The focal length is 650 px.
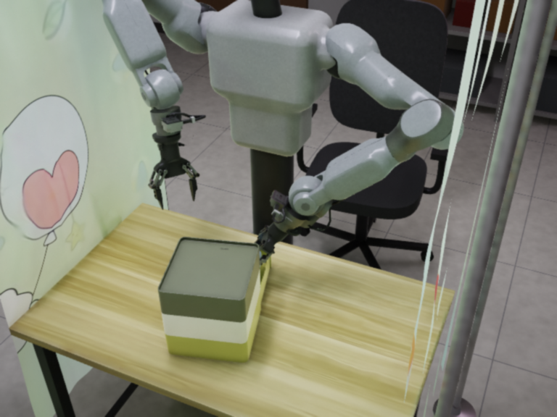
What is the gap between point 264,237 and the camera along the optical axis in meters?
1.708

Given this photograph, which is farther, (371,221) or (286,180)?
(371,221)

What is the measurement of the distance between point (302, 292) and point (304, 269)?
9.4 cm

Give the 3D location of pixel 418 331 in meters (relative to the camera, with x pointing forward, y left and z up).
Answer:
(1.625, -0.353, -0.311)

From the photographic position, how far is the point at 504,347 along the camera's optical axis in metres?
2.549

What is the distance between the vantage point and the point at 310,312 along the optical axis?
1.682 meters

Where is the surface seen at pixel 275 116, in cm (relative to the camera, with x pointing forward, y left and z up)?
(174.0, 0.7, 24.7)

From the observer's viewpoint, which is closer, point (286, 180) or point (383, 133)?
point (286, 180)

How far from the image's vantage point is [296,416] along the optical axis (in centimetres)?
142.5

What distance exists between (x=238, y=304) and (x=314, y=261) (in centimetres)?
46.1

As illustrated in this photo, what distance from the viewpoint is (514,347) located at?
2.545m

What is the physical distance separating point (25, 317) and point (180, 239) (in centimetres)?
46.9

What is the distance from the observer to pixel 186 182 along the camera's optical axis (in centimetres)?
350.7

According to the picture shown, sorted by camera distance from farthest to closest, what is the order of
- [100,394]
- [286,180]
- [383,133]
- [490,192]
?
[383,133], [100,394], [286,180], [490,192]

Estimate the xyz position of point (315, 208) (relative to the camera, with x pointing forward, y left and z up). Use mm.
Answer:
(1552, -88, 1)

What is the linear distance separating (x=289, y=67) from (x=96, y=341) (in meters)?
0.834

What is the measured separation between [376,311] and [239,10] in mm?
862

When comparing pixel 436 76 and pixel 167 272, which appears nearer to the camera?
pixel 167 272

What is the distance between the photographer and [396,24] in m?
2.574

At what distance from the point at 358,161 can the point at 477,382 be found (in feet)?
4.388

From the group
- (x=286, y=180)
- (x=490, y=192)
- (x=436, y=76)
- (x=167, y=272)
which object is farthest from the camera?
(x=436, y=76)

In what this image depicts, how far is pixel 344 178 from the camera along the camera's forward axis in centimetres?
148.5

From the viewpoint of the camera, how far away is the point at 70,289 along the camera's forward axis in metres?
1.756
